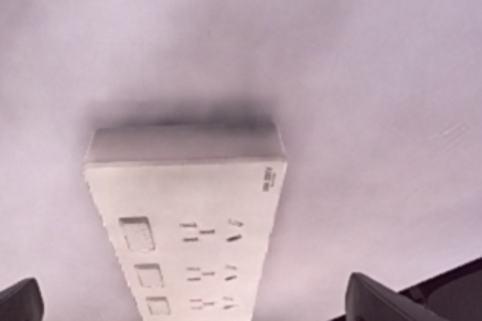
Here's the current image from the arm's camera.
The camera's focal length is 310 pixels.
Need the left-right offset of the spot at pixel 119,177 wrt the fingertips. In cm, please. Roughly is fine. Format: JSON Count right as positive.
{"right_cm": -3}

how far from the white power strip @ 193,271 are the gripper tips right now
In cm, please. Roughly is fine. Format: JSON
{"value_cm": 9}

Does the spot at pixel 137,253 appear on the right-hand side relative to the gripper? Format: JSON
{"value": false}

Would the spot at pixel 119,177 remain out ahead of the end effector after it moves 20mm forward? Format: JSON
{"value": true}

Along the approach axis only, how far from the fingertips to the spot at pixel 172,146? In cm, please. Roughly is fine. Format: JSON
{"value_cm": 5}

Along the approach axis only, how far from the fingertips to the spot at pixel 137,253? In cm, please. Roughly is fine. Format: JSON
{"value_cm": 7}

